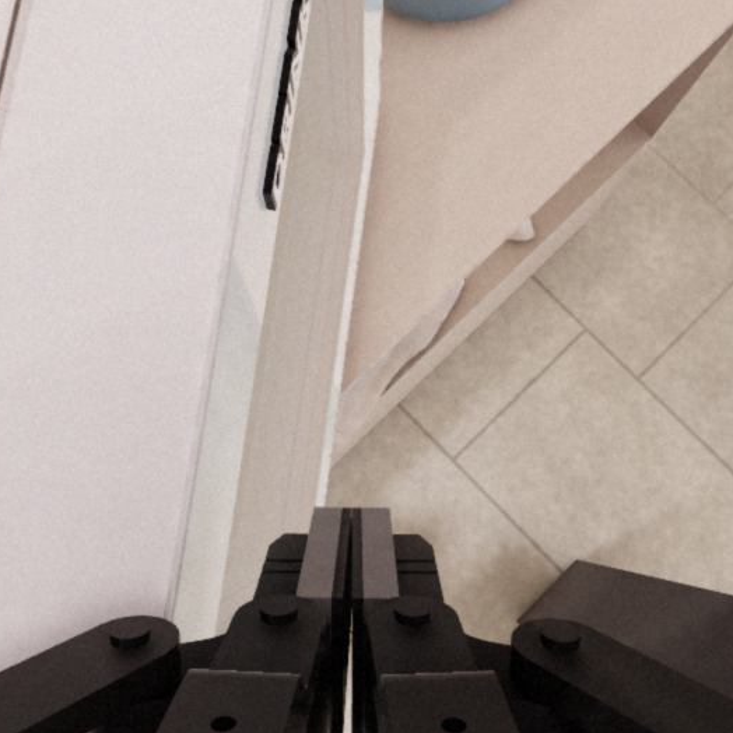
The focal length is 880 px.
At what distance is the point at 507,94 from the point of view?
2.068 feet

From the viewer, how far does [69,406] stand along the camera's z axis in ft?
0.424

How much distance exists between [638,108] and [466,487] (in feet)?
2.995

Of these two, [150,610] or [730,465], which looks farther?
[730,465]

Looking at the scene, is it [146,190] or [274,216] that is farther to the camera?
[274,216]

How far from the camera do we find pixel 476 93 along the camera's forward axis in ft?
2.068

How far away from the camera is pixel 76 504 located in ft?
0.418

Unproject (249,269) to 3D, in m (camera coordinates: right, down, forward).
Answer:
(-0.022, -0.018, 0.165)

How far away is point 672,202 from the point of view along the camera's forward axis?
60.55 inches

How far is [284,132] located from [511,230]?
45.7 centimetres

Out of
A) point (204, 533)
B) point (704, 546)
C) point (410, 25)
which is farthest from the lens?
point (704, 546)

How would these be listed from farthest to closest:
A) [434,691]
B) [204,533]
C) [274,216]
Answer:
[274,216] > [204,533] > [434,691]

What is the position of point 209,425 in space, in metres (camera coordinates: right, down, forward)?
(-0.025, 0.010, 0.142)

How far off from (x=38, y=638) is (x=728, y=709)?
9.0cm

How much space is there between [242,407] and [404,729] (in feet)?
0.349

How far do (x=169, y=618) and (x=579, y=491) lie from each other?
139.2cm

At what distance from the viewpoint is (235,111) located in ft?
0.452

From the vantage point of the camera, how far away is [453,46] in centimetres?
63.6

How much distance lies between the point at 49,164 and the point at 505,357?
138.7cm

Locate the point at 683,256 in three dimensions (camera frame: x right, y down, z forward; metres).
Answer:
(0.549, -0.190, 1.522)

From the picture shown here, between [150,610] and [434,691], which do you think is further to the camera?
[150,610]

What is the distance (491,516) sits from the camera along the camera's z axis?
1449mm

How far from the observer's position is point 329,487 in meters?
1.455
